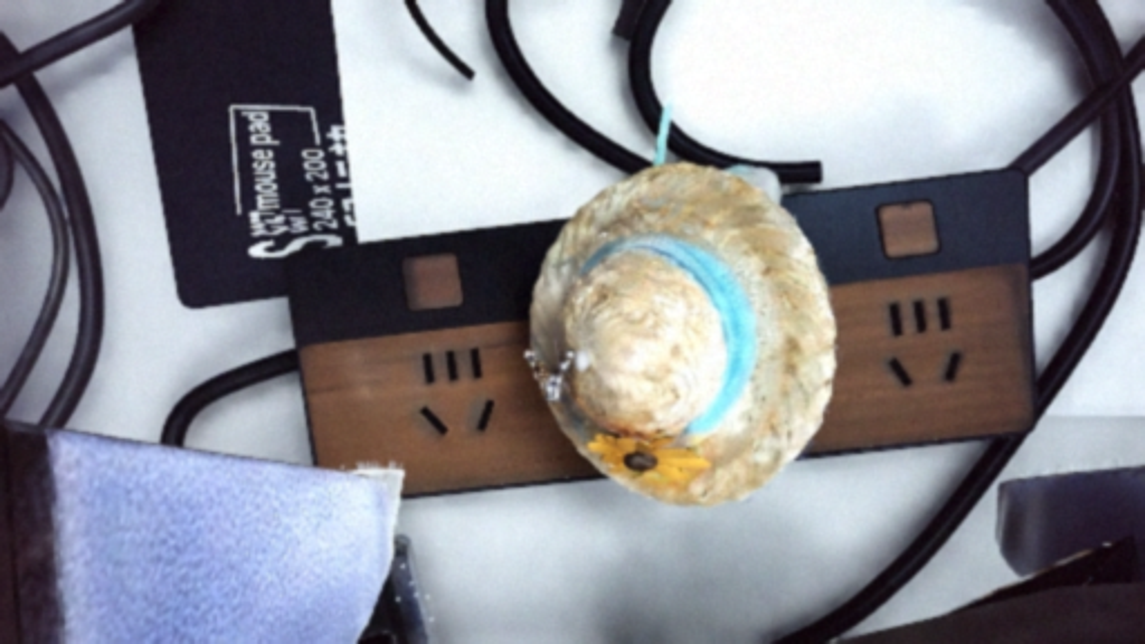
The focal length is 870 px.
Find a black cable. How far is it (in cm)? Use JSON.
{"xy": [1128, 117], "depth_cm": 25.4}
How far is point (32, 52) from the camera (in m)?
0.253
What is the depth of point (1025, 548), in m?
0.115
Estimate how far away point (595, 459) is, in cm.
20.4
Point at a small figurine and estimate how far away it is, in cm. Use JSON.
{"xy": [672, 358], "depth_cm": 16.6}
